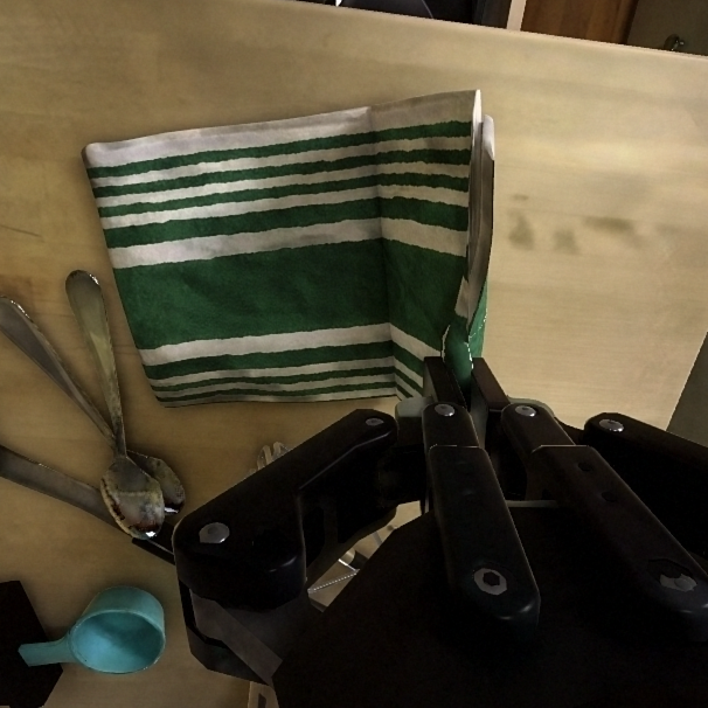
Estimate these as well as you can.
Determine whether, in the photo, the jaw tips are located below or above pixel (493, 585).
above

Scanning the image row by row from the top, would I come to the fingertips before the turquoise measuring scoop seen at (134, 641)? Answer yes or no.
yes

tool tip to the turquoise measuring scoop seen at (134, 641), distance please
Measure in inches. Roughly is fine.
16

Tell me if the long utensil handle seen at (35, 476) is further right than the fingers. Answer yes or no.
no

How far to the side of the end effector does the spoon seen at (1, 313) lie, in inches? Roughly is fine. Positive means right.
-10

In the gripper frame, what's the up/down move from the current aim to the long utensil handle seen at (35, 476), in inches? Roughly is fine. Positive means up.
-5

